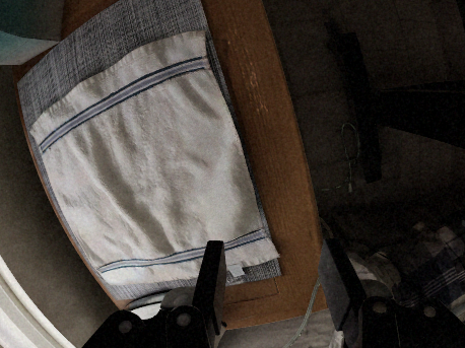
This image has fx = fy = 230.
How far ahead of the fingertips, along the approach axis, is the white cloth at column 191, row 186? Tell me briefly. About 16.3 cm, forward only.
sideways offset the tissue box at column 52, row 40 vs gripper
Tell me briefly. 28.6 cm left or so.
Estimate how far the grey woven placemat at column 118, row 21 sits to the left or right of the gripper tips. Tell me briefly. From here, 17.9 cm left.
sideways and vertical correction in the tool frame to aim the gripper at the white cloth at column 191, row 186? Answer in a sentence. Shift 8.7 cm left and 3.3 cm down.
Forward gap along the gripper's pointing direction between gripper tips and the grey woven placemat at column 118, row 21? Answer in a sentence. I'd say 17.4 cm.
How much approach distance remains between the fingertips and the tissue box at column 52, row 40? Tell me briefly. Around 15.3 cm to go.
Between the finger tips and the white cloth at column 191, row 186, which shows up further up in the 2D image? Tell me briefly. In the 2D image, the white cloth at column 191, row 186 appears further up.
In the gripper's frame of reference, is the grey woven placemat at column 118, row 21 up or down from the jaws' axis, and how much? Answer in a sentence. I'd say 18.5 cm up.
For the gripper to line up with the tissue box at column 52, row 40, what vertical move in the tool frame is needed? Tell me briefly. Estimate: 19.0 cm up.
